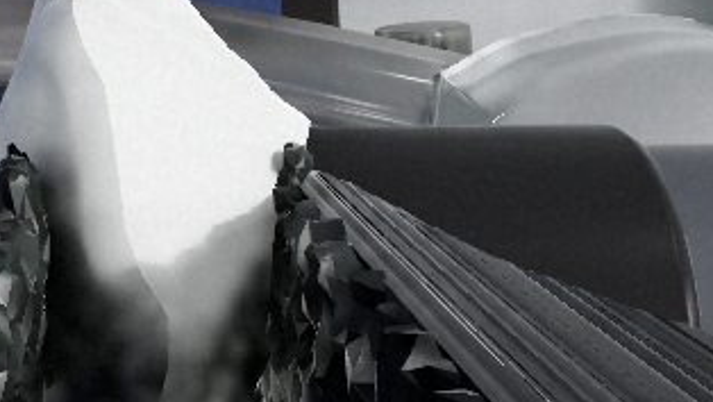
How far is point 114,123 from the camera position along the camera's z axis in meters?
0.081

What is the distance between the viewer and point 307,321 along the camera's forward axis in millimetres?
78

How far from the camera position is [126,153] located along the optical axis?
0.081 metres

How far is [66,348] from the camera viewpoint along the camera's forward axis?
85mm

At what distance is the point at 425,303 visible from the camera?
60 millimetres

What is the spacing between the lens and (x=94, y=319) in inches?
3.24

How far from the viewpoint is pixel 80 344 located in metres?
0.084
